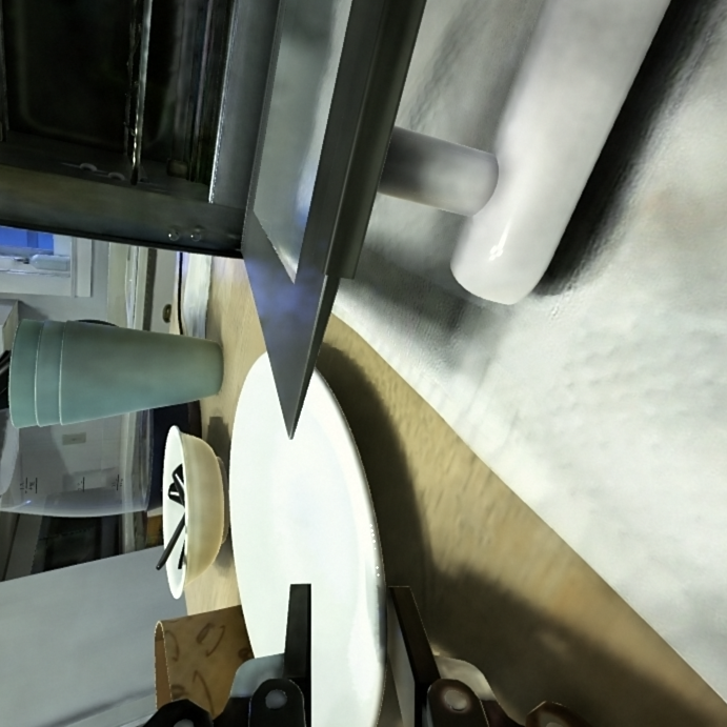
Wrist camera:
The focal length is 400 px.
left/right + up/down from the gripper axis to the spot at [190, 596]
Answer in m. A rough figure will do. It's 0.16 meters left and 0.23 meters down.
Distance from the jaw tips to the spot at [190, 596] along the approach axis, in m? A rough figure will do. About 0.35 meters along the axis.
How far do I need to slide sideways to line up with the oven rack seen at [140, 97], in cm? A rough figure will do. Close to 10 centimeters left.
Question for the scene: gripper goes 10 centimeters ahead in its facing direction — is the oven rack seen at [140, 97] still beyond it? No.
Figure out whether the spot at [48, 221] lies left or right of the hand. It's left for the spot at [48, 221].
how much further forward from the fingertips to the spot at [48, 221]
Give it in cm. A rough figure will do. It's 8 centimeters.
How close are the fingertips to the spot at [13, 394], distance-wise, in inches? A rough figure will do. 11 inches away.
